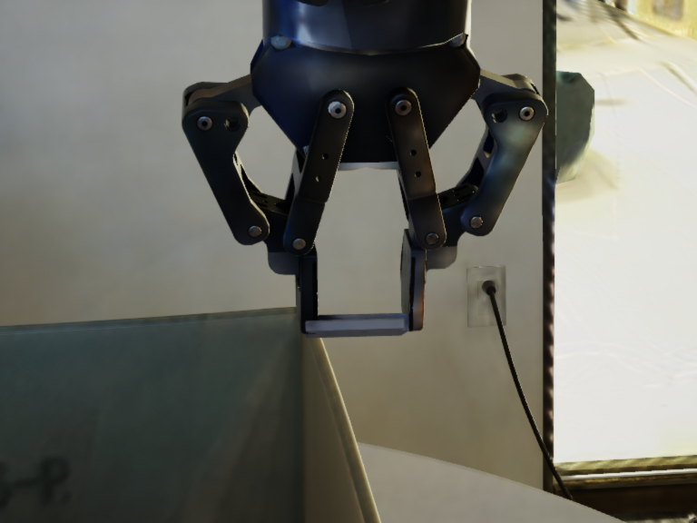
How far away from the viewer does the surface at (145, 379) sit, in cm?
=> The distance between the camera and the surface at (145, 379) comes out to 63.6 cm.
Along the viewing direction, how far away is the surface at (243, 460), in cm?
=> The surface at (243, 460) lies at roughly 65.4 cm from the camera.
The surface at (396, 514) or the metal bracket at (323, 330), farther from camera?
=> Of the pair the surface at (396, 514) and the metal bracket at (323, 330), the one farther out is the surface at (396, 514).
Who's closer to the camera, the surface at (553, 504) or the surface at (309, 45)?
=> Comparing the surface at (553, 504) and the surface at (309, 45), the smaller distance from the camera belongs to the surface at (309, 45).
